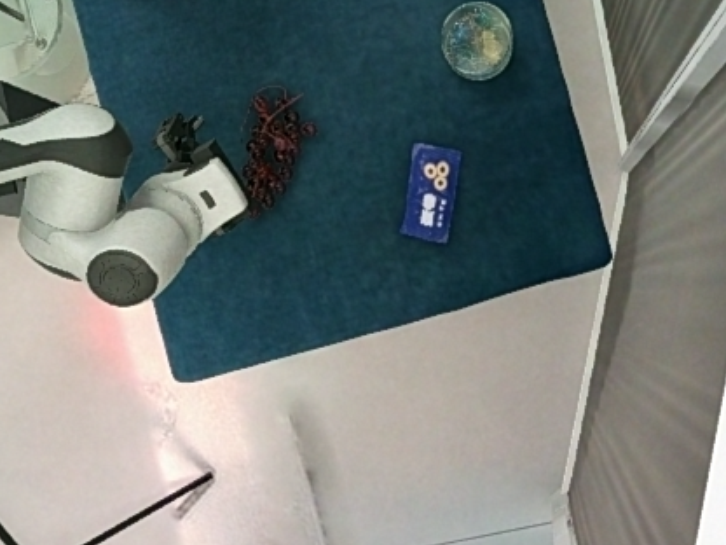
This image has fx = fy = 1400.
> How far away does the blue cookie packet at 428,198 sit from the point where this was shot? Measure in feet.
Close to 6.0 feet.
> need distance the blue cookie packet at 428,198 to pixel 451,165
Measure in feet.
Around 0.2 feet, point to point.
> Looking at this photo, what's the depth of pixel 77,227? Measure in feet.
4.8 feet, roughly.
